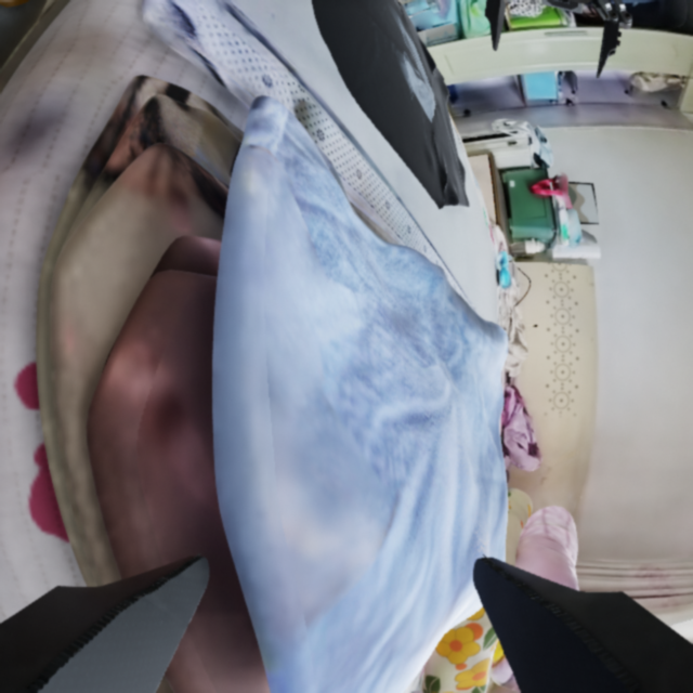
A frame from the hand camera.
Measured from the camera, the light blue folded garment @ <369, 459> is 4.0 inches away.
The straight-line distance between the green storage bin @ <539, 223> and the folded beige cloth @ <161, 191> is 77.2 inches.
From where the picture was taken, the spot at pixel <199, 203> is about 4.4 inches away.
The nearer to the camera, of the beige crumpled cloth @ <521, 350> and the grey board @ <445, 234>, is the grey board.
Relative to the camera, the folded beige cloth @ <161, 191> sits at a depth of 3.8 inches.
The distance between the lens and the green storage bin @ <539, 223> is 62.6 inches.
Out of the spot at pixel <242, 610> and the spot at pixel <461, 210>, the one further from the camera is the spot at pixel <461, 210>.
From the viewpoint of this photo, the spot at pixel <227, 351> is 2.9 inches away.
